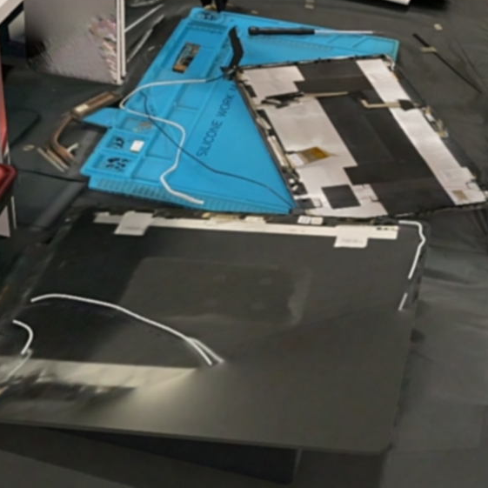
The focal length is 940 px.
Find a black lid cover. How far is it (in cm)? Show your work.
Pixel: (343, 300)
Edge pixels: (9, 303), (409, 339)
Size in the image = sqrt((409 - 9)**2 + (339 - 303)**2) = 402 px
Physical size ~ 34.3 cm
Depth = focal length * physical size / size in the image = 940 * 34.3 / 402 = 80.2 cm
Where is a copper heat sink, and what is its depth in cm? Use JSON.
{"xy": [105, 102], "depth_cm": 111.5}
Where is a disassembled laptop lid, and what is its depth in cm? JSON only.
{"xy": [349, 142], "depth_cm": 109.0}
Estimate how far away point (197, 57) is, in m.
1.236
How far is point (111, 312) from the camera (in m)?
0.788
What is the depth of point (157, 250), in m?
0.850
